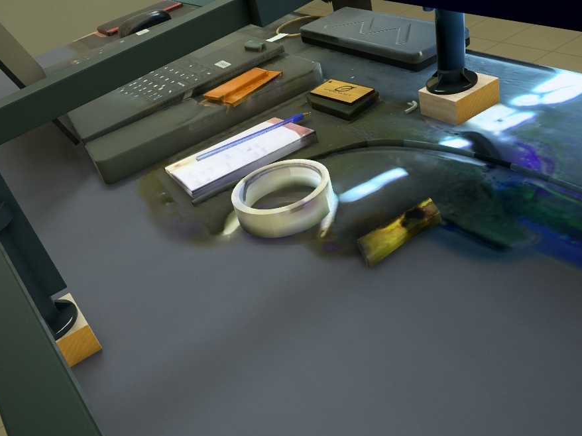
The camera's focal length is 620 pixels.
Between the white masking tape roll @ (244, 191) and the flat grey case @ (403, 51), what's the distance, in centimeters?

29.8 cm

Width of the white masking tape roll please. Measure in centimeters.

8.5 cm

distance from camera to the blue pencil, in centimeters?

69.0 cm

